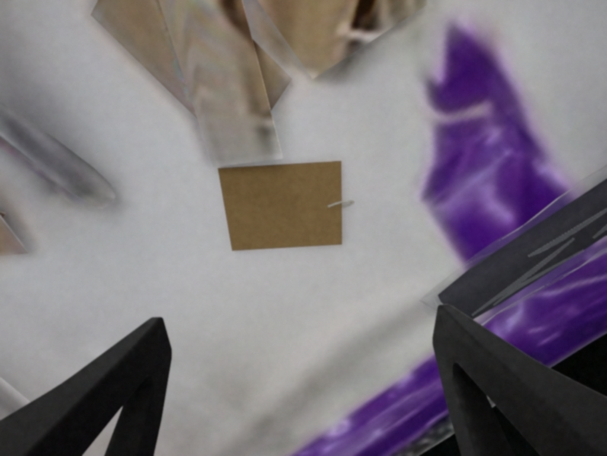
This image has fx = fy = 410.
What is the up/down distance the TCP must travel in the tool frame to align with the brown flat strip at pixel <216, 48>? Measure in cm.
6.1cm up

Lateral offset, tool tip to the brown paper tag at pixel <254, 222>? Measure in cm.
1.9cm to the left

Estimate the straight-line distance from the gripper tips to the surface at <8, 123>. Measure in cm.
Around 12.4cm

my fingertips and the surface at <2, 382>: how far apart? Measure in cm.
Around 20.3cm

Along the approach vector, what's the offset from the TCP to the brown flat strip at pixel <216, 48>? Measure in cm.
Around 6.9cm

To center the surface at <233, 120> on the gripper's axis, what sideways and vertical motion is required? Measure in cm.
2.4cm to the left, 3.7cm up

Estimate how far the brown flat strip at pixel <216, 48> sits to the left or right of the gripper tips. Measure in cm.
2.7cm to the left

At what distance from the camera does the brown paper tag at pixel <254, 222> appear? Measure in cm.
Around 17.8cm

